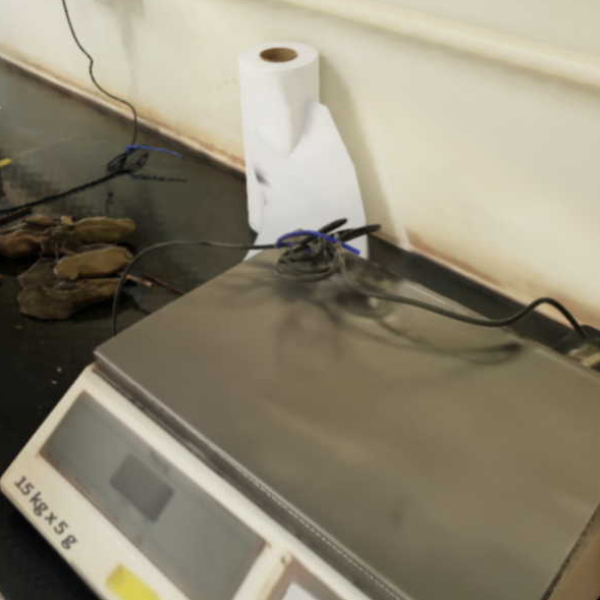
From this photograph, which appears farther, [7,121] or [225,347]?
[7,121]

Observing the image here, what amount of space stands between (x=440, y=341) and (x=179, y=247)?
1.259 feet

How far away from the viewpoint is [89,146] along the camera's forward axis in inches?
46.07

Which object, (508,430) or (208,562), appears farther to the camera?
(508,430)

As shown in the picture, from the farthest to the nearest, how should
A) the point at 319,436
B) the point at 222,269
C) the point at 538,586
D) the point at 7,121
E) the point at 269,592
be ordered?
the point at 7,121 → the point at 222,269 → the point at 319,436 → the point at 269,592 → the point at 538,586

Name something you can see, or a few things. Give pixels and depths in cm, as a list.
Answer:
- steel weighing pan (494, 425): 59.6 cm
- large scale (118, 483): 60.9 cm
- coiled power cord (338, 238): 71.4 cm

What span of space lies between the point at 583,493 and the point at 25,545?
14.65 inches

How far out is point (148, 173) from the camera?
1101 mm

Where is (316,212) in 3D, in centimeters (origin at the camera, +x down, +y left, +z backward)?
(-9.0, -1.7, -92.6)

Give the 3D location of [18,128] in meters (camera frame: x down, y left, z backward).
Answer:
(-0.238, 0.392, -1.221)

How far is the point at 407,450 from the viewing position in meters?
0.58

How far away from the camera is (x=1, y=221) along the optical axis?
3.315 feet

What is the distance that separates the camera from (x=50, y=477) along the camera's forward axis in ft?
2.08

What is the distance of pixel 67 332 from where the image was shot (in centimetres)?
83.8

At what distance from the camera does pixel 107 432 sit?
2.067 feet

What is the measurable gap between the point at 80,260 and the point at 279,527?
17.23 inches

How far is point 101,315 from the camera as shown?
2.822 ft

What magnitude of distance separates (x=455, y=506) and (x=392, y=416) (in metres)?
0.08
